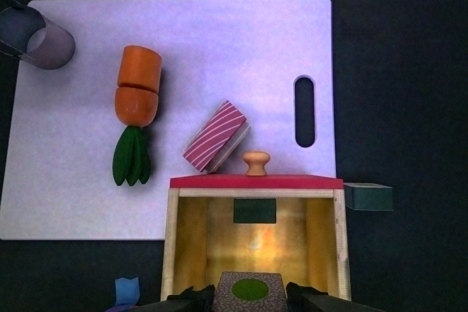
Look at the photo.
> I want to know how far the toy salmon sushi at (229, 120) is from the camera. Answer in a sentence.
From the viewpoint of this photo, the toy salmon sushi at (229, 120) is 8.0 inches away.
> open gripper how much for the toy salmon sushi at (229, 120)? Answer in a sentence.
The physical width of the toy salmon sushi at (229, 120) comes out to 1.0 inches.
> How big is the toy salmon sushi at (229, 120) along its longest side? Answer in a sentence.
The length of the toy salmon sushi at (229, 120) is about 2.7 inches.
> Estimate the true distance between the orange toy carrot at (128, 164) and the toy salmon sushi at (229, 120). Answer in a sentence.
distance from the orange toy carrot at (128, 164) to the toy salmon sushi at (229, 120) is roughly 4.2 inches
